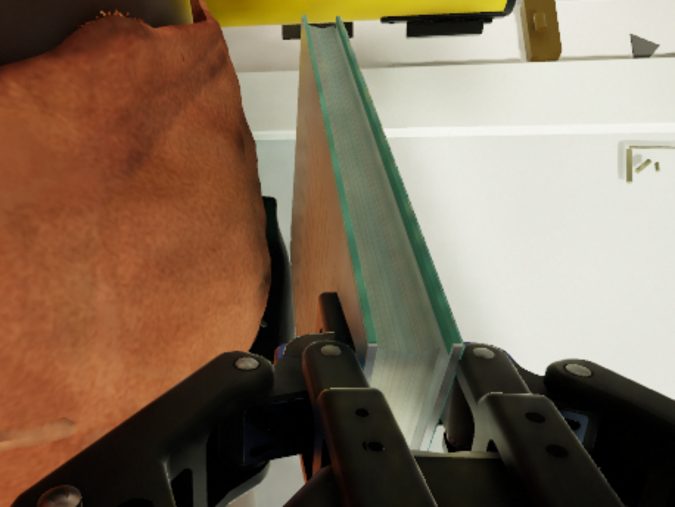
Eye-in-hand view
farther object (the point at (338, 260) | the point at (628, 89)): the point at (628, 89)
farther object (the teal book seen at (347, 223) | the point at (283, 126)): the point at (283, 126)
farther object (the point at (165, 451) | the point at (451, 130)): the point at (451, 130)
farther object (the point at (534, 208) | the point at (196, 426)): the point at (534, 208)
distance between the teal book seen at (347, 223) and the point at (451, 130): 80.5 cm
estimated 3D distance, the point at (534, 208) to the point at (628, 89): 24.5 cm
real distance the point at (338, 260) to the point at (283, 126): 80.1 cm
